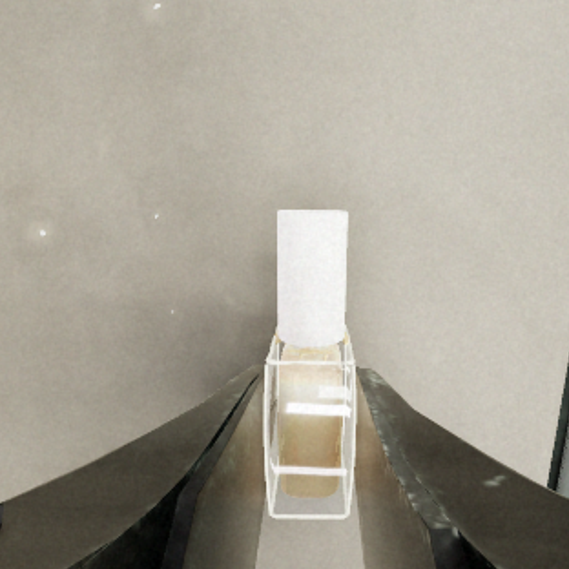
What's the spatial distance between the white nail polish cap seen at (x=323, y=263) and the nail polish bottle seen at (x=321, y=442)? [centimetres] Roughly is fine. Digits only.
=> 4
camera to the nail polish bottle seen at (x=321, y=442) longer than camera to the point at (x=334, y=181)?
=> no
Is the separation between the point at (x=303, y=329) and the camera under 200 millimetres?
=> yes
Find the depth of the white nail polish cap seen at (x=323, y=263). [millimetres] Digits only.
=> 84
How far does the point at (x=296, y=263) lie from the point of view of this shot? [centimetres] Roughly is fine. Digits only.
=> 9
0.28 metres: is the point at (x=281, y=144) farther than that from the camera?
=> no
